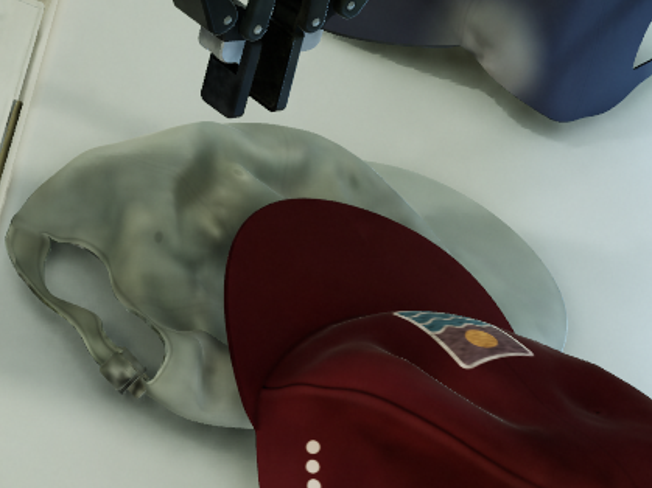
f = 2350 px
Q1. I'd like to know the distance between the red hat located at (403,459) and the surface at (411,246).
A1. Best guess: 179 mm.

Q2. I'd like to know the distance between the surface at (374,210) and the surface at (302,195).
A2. Best guess: 38 mm.

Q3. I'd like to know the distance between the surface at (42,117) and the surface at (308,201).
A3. Best guess: 144 mm.

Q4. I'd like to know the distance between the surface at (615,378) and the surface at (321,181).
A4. Best guess: 184 mm.

